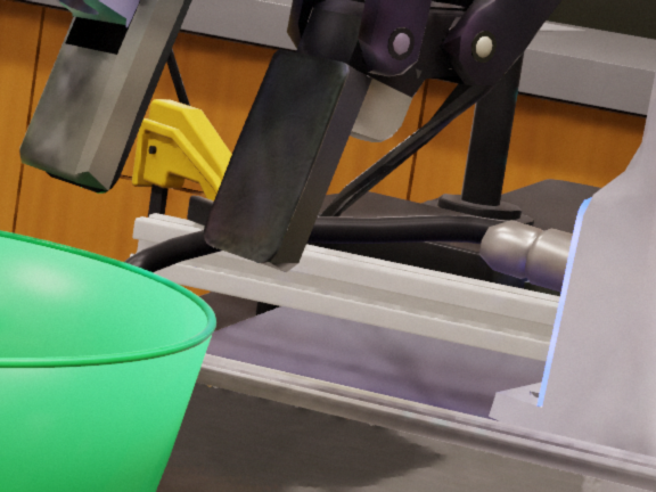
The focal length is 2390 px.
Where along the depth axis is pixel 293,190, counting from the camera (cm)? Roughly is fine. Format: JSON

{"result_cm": 41}

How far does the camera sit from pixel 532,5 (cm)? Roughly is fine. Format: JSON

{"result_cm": 43}

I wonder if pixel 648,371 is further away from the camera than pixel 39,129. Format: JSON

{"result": true}

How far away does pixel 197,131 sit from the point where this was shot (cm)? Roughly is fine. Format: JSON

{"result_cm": 109}

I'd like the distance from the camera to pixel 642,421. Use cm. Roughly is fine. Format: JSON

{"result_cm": 78}

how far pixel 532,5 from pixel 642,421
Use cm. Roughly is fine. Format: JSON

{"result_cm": 36}

